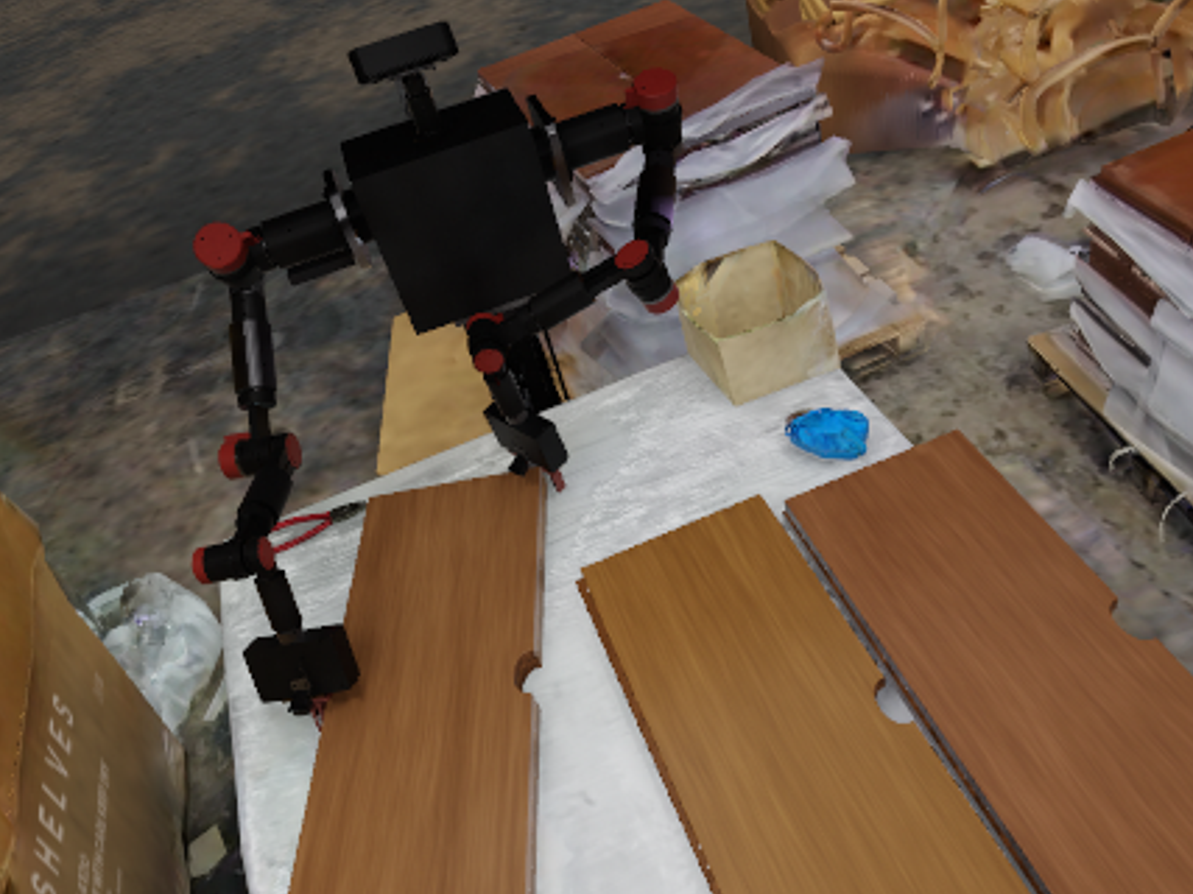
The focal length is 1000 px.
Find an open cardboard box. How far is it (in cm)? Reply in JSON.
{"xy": [775, 333], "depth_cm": 175.7}
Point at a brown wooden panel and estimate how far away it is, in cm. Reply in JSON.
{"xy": [948, 543], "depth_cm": 148.8}
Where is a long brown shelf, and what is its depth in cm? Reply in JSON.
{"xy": [442, 833], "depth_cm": 130.8}
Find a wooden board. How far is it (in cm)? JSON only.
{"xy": [887, 669], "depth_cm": 138.8}
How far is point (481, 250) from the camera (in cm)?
168.0
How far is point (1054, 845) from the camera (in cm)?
115.5
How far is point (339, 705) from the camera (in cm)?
148.6
